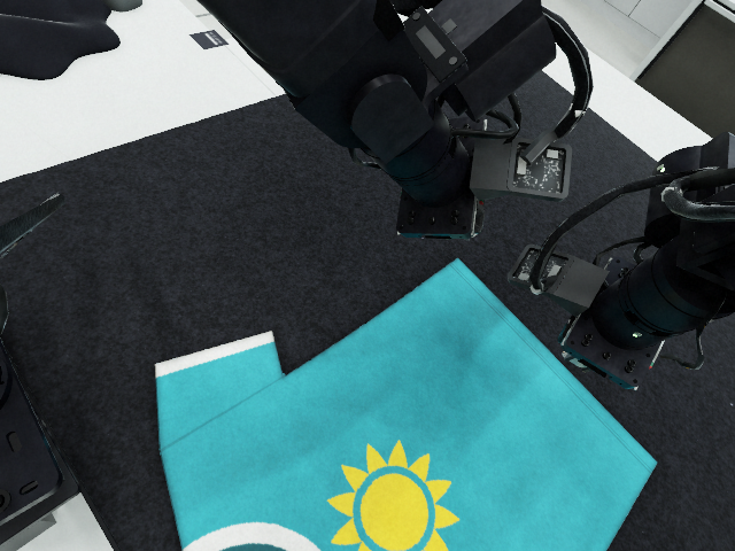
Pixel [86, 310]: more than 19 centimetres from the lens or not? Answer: yes
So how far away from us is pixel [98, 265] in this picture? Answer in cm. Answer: 44.4 centimetres, roughly.
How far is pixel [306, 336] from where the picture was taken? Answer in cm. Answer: Maybe 45.9 centimetres.
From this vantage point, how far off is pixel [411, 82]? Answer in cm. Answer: Looks like 21.4 centimetres.
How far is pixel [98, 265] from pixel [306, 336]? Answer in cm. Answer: About 22.5 centimetres.
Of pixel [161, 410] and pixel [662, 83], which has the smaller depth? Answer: It looks like pixel [161, 410] is nearer.
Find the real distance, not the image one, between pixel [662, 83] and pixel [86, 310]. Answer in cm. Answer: approx 178.6 centimetres
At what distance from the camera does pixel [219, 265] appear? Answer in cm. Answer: Roughly 47.8 centimetres.
